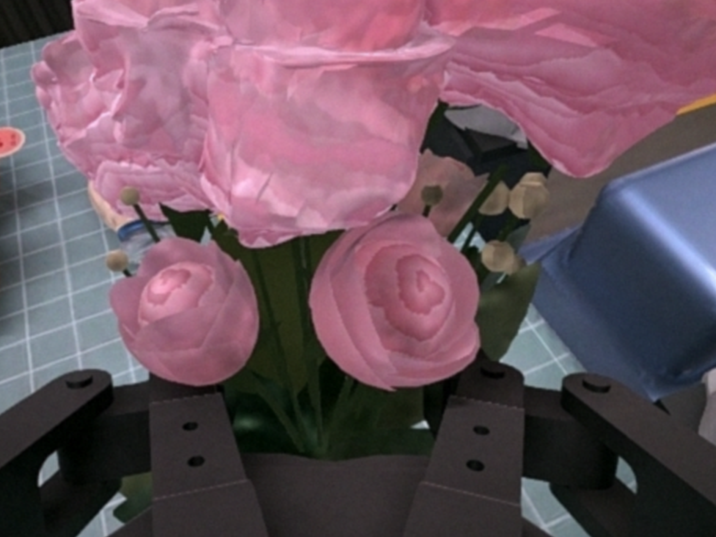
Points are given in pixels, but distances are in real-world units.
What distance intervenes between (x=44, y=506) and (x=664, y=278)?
2.084 feet

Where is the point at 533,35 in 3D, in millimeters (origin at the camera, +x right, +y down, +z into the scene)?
(21, -29, 68)

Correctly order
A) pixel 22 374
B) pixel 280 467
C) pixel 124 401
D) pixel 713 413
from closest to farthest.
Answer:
1. pixel 280 467
2. pixel 124 401
3. pixel 713 413
4. pixel 22 374

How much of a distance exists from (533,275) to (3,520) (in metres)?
0.122

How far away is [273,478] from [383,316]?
2.9cm

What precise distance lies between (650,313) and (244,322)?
0.648 metres

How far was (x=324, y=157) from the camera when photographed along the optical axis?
0.063 metres

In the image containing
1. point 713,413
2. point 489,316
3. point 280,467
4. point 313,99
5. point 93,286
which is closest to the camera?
point 313,99

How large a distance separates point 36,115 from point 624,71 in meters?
0.874

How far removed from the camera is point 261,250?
5.80 inches

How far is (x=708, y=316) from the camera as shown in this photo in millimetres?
572

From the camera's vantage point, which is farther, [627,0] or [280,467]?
[280,467]

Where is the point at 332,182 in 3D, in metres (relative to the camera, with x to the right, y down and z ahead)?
(-0.003, -0.010, 0.063)

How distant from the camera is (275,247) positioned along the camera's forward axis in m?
0.100

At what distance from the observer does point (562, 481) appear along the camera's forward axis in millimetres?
112

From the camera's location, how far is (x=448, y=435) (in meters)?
0.084

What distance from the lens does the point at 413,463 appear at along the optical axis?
3.47 inches

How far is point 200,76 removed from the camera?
7.0 cm

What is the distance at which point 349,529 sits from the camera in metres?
0.073

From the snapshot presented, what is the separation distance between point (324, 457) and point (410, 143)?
0.102 m

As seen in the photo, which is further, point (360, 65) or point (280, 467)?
point (280, 467)

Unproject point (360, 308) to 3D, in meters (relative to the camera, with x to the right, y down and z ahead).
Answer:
(0.000, 0.006, 0.082)

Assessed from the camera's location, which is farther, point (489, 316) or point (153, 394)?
point (489, 316)
